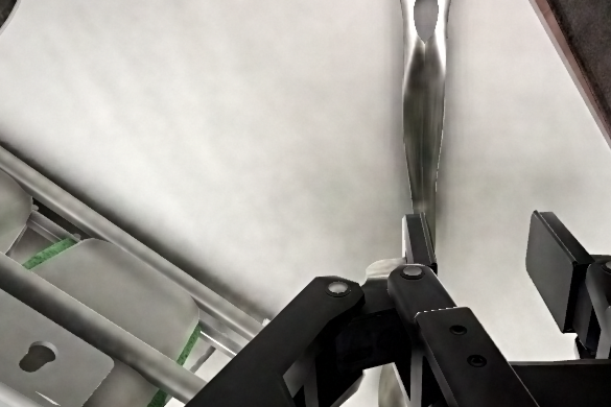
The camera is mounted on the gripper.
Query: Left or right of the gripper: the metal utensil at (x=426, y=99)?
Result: left
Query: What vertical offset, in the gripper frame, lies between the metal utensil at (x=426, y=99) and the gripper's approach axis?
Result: up 3.8 cm
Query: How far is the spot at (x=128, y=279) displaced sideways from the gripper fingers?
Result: left 13.1 cm
